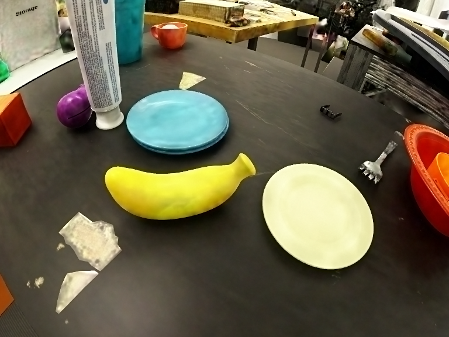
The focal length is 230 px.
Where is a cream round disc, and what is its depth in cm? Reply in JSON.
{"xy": [305, 199], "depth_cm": 17.9}
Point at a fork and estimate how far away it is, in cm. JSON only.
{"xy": [369, 166], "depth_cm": 21.6}
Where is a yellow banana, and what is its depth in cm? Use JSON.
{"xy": [142, 189], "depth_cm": 13.3}
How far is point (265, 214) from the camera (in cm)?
16.0
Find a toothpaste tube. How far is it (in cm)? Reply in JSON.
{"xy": [95, 26], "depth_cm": 14.4}
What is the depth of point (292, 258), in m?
0.146
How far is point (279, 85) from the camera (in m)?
0.320
